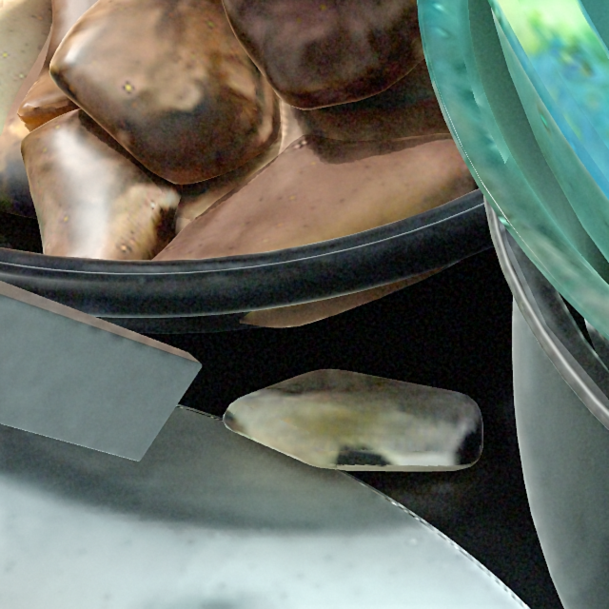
(1) Quick one: depth of the surface at (247,119)? Roughly is fine.
Solution: approximately 0.59 meters
(2) Report the depth value at the surface at (214,44). Roughly is fine.
Solution: approximately 0.59 meters
(3) Estimate how far from the lens the surface at (145,120) is. Roughly is fine.
Solution: approximately 0.58 meters
(4) What's the distance from my viewpoint to the surface at (252,135)? Roughly is fine.
Solution: approximately 0.59 meters
(5) Compute the depth of the surface at (575,375) in camera coordinates. Roughly is fine.
Solution: approximately 0.41 meters
(6) How far off is the surface at (461,134) from whoever took this picture? Roughly is fine.
Solution: approximately 0.39 meters
(7) Is the surface at (470,245) less than 1 meter out from the lens? Return a boolean.
Solution: true
